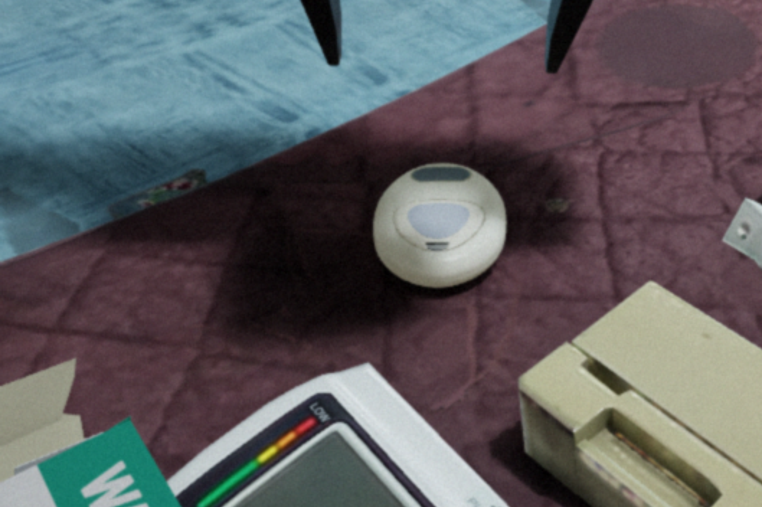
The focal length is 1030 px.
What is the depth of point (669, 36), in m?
0.559
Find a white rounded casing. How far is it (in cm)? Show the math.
Location: (424, 221)
Edges: (394, 226), (480, 226)
Span in pixels = 480 - 394 = 86 px
Real span ≈ 3.4 cm
Depth = focal length × real span / span in pixels = 1030 × 3.4 / 86 = 40.7 cm
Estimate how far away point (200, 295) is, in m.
0.403
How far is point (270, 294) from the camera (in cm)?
40.5
